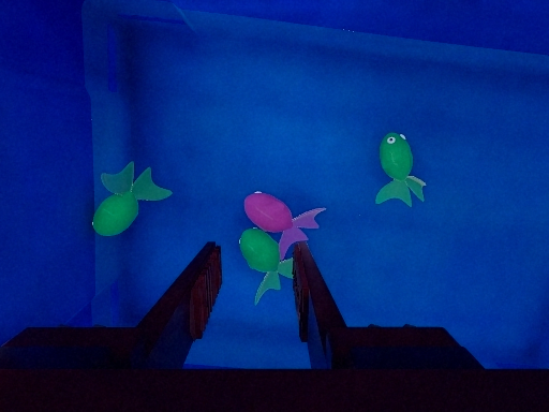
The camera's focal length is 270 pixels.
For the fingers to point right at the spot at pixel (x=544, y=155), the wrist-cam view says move up.
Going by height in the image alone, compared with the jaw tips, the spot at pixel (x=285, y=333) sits lower.
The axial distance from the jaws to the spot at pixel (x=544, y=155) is 32 mm.
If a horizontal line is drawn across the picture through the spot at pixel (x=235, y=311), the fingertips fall above it.
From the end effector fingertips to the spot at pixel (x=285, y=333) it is 70 mm.
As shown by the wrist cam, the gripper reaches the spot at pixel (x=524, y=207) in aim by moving up.
